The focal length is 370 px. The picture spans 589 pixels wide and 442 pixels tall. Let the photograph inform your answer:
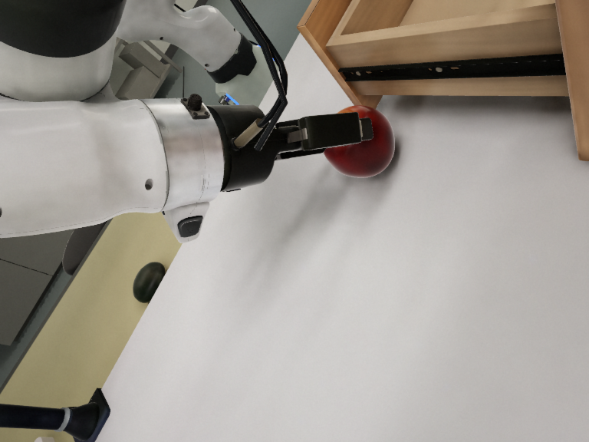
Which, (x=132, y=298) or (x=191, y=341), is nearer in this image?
(x=191, y=341)

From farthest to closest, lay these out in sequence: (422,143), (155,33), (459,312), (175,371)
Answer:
(155,33)
(175,371)
(422,143)
(459,312)

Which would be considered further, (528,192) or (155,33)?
(155,33)

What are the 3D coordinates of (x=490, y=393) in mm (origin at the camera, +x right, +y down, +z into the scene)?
(151, 133, 289)

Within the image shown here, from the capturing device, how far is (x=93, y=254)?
1.021 m

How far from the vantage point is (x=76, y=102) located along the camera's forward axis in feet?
0.823

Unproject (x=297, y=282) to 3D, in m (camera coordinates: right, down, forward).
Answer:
(0.004, 0.074, 0.456)

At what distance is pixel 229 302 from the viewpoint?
1.686 feet

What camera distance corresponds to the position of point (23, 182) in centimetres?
21.5

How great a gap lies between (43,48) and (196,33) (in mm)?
619

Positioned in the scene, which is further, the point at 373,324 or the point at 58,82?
the point at 373,324

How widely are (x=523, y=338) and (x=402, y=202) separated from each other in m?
0.177

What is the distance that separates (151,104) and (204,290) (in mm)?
346

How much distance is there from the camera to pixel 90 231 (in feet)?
5.578

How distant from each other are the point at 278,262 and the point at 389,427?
0.762ft

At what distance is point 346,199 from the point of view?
1.530 feet

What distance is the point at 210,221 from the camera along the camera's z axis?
0.631m

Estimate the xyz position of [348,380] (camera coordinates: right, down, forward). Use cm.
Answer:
(5.2, 15.4, 36.2)

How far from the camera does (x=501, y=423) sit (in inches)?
10.88

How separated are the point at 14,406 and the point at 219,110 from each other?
0.509m

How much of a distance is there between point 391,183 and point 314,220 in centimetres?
11.0

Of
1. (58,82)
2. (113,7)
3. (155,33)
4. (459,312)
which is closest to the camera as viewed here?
(113,7)

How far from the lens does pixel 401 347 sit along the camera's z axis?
34.5 cm
